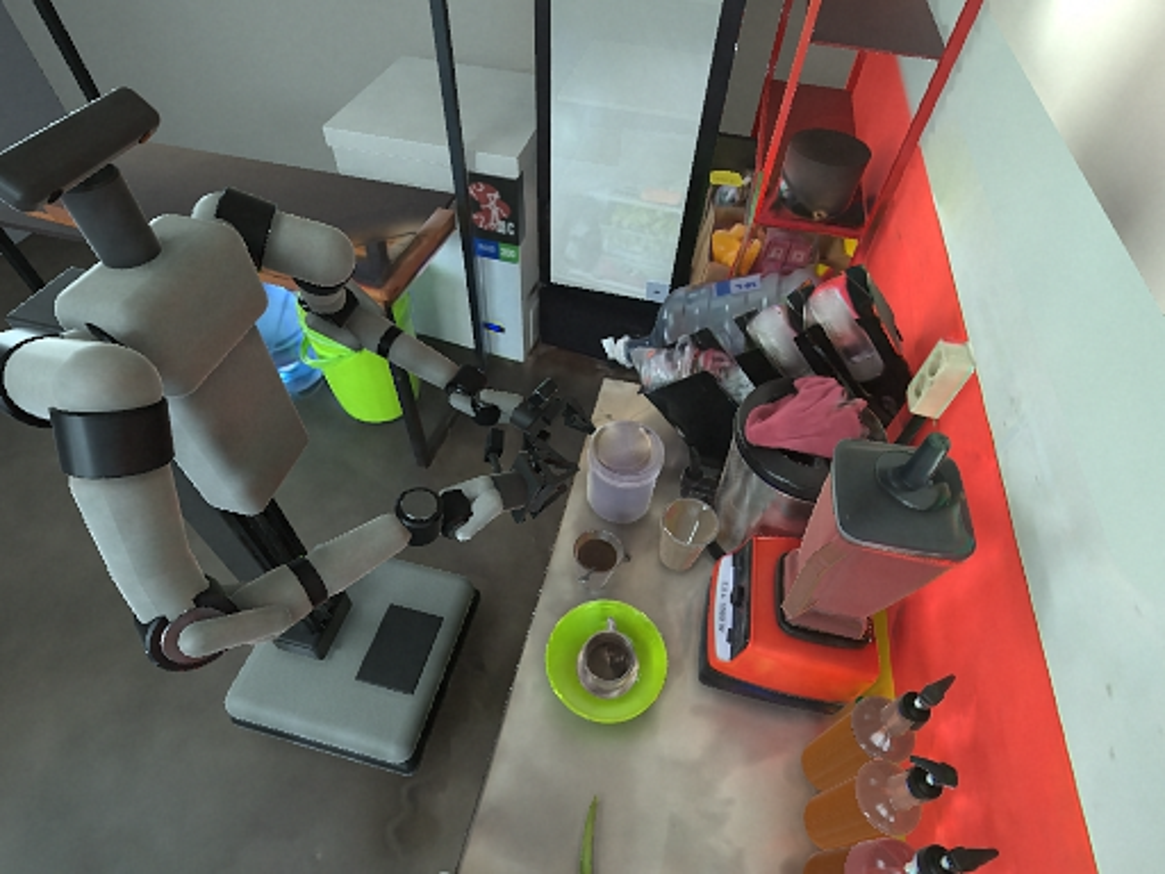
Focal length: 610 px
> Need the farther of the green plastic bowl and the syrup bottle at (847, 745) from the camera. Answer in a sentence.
The more distant is the green plastic bowl.
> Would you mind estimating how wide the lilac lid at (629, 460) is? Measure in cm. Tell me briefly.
12.7 cm wide.
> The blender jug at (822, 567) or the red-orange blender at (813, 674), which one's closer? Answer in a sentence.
The blender jug is nearer the lens.
